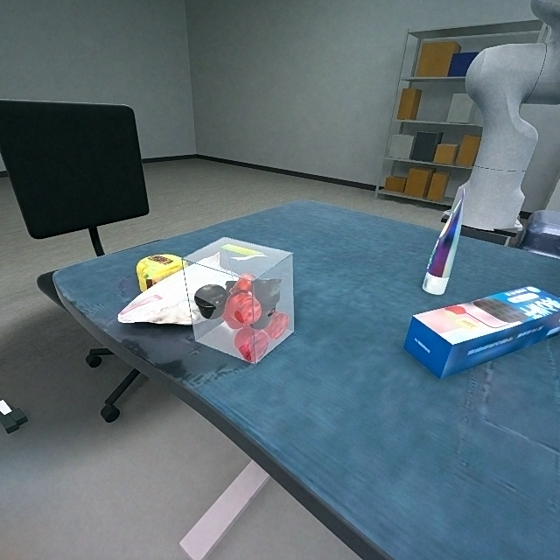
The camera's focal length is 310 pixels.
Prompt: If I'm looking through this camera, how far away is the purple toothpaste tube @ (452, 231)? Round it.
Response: ~17 inches

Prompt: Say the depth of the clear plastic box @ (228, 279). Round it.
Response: ~12 inches

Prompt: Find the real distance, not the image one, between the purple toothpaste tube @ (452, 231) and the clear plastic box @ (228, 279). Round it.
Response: ~13 inches

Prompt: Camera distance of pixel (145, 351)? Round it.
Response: ~14 inches

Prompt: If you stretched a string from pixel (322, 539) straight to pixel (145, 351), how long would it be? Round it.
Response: ~32 inches

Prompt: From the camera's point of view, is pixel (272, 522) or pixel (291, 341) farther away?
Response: pixel (272, 522)

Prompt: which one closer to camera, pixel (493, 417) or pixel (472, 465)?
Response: pixel (472, 465)

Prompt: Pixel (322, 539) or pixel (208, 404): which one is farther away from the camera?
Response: pixel (322, 539)

